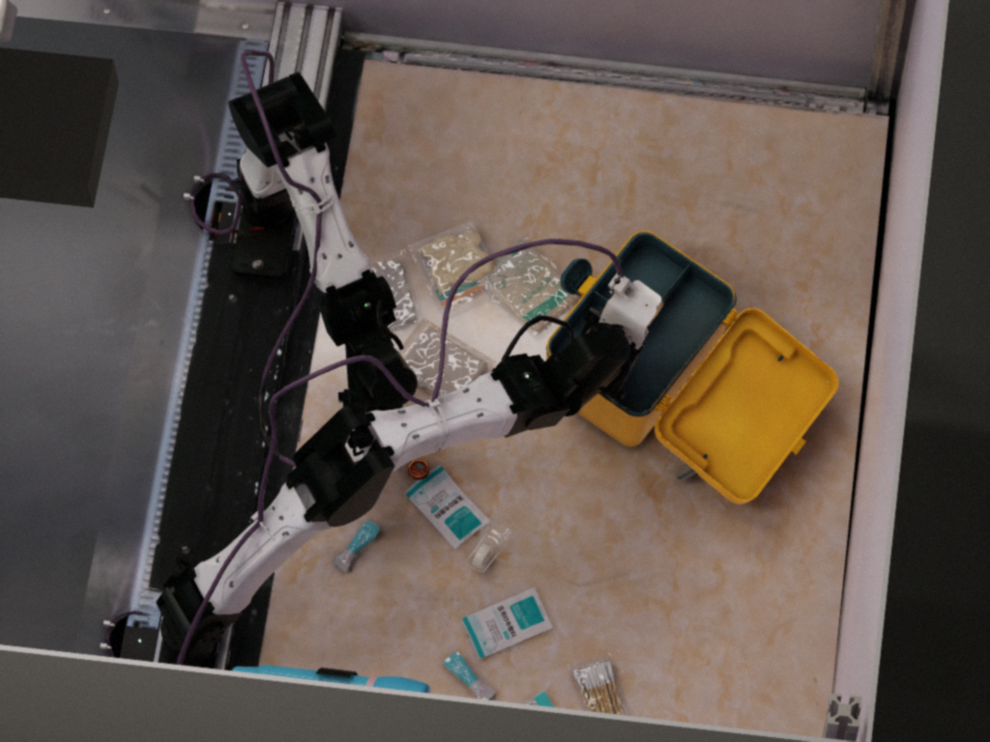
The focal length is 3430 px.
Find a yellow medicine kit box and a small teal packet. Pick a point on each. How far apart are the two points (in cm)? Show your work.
Yellow medicine kit box: pixel (719, 421), depth ≈ 426.7 cm
Small teal packet: pixel (456, 661), depth ≈ 421.4 cm
Difference in the image plane ≈ 44.0 cm
Depth difference = 426.7 - 421.4 = 5.3 cm
Distance = √(difference in the image plane² + depth difference²) = √(44.0² + 5.3²) = 44.3 cm
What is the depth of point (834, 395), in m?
4.36
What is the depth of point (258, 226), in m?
4.45
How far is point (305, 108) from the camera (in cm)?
406.1
